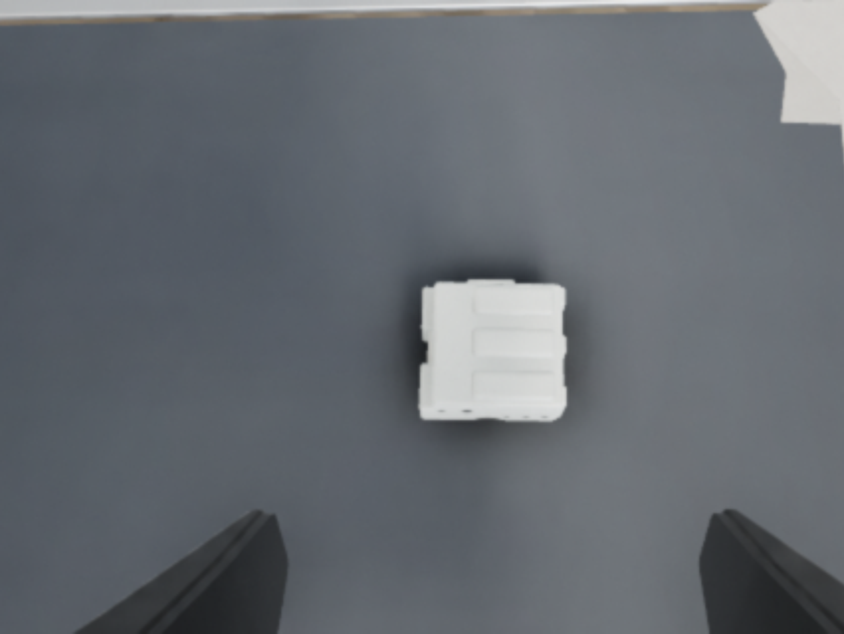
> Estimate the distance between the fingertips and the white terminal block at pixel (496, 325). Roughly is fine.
6 centimetres
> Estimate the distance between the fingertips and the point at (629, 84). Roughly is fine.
12 centimetres
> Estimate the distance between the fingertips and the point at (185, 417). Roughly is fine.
8 centimetres
